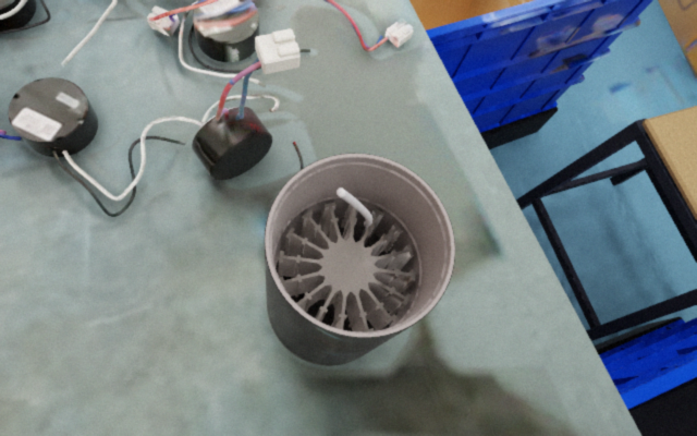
Input: How far does the camera sit from the squat black cylinder @ (66,123)? Give it in centimeters.
Output: 39.6
Input: Work out how far the small black cylinder @ (220,138) is from the camera's viewpoint. Give it in centimeters.
Output: 38.1
Input: Distance of pixel (274,64) from the lens? Give it in centimeters.
Output: 27.0
Input: Using depth, how far is the squat black cylinder @ (66,123) from the small black cylinder @ (220,138)? Give it in centimeters.
Output: 12.2
Input: Pixel (601,428) vs pixel (644,150): is the first one nearer the camera? Return a boolean.
Output: True
Input: How far into the scene is pixel (76,162), counting from the camera? Give it in centimeters.
Output: 41.7
Input: Pixel (504,234) vs pixel (581,131): is the first one nearer the camera? Return a boolean.
Output: True
